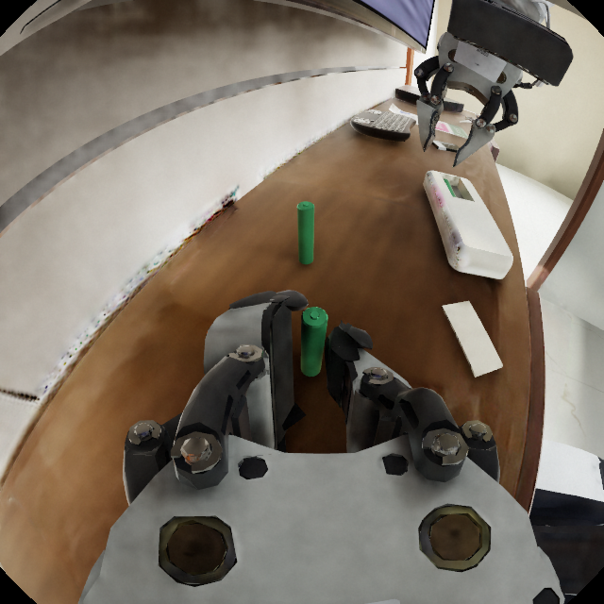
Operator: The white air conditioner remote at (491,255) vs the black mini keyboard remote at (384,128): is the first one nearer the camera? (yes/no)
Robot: Yes
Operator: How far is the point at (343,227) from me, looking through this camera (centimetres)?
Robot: 21.2 cm
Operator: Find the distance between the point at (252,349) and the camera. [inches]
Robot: 2.7 in
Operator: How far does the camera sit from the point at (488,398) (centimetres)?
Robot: 12.3 cm
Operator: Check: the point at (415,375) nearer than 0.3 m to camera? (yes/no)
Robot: Yes
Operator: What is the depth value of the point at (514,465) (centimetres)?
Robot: 9.7 cm
